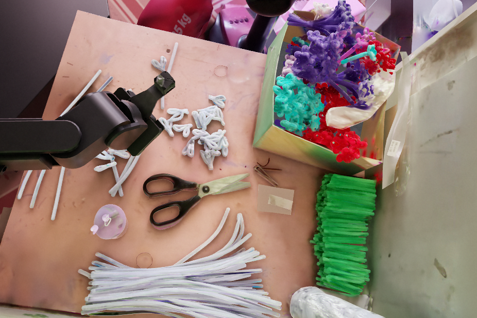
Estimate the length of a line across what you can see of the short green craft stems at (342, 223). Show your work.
Actual span: about 22.1 cm
Opposite edges: (337, 290), (346, 174)
Span in pixels = sqrt((346 - 337)^2 + (290 - 174)^2) = 116 px
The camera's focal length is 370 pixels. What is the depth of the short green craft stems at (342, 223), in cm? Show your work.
Distance from the camera = focal length * actual span / span in pixels = 370 * 22.1 / 116 = 70.5 cm
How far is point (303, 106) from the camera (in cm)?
65.7
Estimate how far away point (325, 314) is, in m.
0.615
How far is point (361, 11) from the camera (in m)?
1.370
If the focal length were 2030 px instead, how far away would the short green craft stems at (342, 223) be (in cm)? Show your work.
Distance from the camera = focal length * actual span / span in pixels = 2030 * 22.1 / 116 = 386.8 cm
